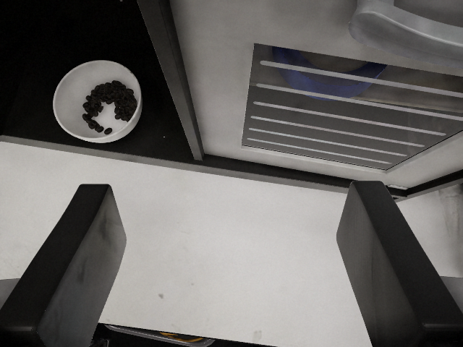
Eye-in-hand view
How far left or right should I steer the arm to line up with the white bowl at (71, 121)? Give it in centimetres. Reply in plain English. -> With respect to the gripper tips, the lateral displacement of the white bowl at (71, 121) is 22.3 centimeters to the left.
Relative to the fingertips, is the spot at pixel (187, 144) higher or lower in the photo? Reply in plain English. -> In the photo, the spot at pixel (187, 144) appears higher than the fingertips.
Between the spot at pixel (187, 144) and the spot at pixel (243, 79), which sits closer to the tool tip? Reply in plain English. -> From the fingertips, the nearer of the spot at pixel (187, 144) and the spot at pixel (243, 79) is the spot at pixel (243, 79).
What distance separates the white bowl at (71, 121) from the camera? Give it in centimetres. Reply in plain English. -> The photo places the white bowl at (71, 121) at a depth of 43.8 centimeters.
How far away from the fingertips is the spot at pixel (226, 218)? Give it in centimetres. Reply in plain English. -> The separation between the fingertips and the spot at pixel (226, 218) measures 42.7 centimeters.
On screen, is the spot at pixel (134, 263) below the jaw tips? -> Yes.
